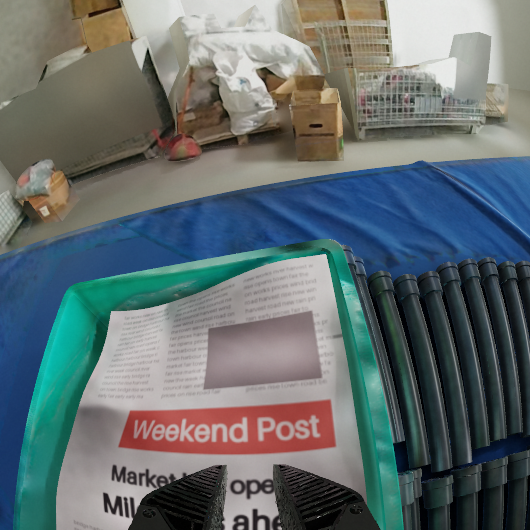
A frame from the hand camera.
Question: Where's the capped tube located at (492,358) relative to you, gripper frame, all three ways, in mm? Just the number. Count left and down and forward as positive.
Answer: -292, -5, 127

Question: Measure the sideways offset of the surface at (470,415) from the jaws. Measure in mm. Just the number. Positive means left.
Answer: -248

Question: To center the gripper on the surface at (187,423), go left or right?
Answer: left

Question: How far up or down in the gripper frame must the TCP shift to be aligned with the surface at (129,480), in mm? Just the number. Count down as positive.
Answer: 49

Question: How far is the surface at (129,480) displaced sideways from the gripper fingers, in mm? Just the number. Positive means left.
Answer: 86

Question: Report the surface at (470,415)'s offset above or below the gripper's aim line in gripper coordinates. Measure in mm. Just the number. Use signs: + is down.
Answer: 52

